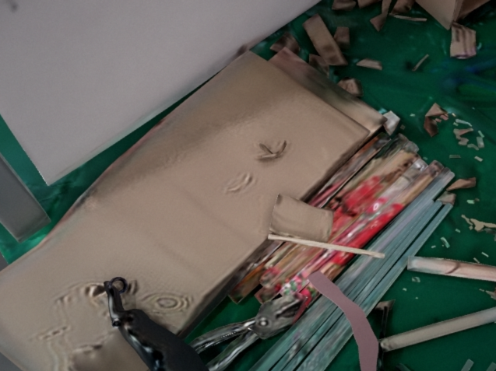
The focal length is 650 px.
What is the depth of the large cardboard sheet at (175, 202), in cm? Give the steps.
Real span ~ 42.1 cm
Endpoints: (22, 370), (291, 77)
Span in pixels = sqrt((291 - 22)**2 + (370 - 77)**2) = 398 px
Distance from the camera = focal length * real span / span in pixels = 650 * 42.1 / 398 = 68.8 cm
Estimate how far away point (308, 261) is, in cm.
66.0
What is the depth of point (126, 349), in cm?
62.3
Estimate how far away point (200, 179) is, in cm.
69.7
